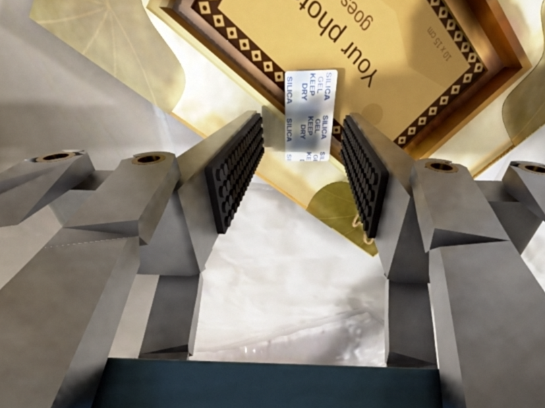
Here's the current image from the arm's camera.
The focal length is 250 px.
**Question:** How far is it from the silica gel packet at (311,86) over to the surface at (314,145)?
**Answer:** 29 mm

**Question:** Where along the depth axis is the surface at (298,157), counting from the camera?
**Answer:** 149 mm

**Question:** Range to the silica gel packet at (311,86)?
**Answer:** 130 mm

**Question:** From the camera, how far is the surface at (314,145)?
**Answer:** 143 mm

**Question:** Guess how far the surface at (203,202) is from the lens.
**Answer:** 64 mm

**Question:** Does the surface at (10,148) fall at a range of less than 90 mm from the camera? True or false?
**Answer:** false

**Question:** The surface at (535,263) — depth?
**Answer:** 215 mm

